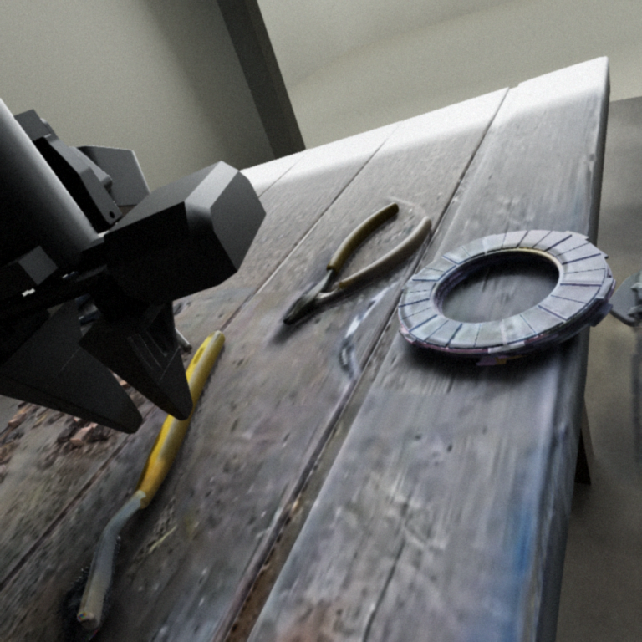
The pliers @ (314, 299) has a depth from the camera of 30.4 cm.
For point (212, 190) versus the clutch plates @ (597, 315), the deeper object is the clutch plates @ (597, 315).
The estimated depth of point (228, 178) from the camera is 17.9 cm.
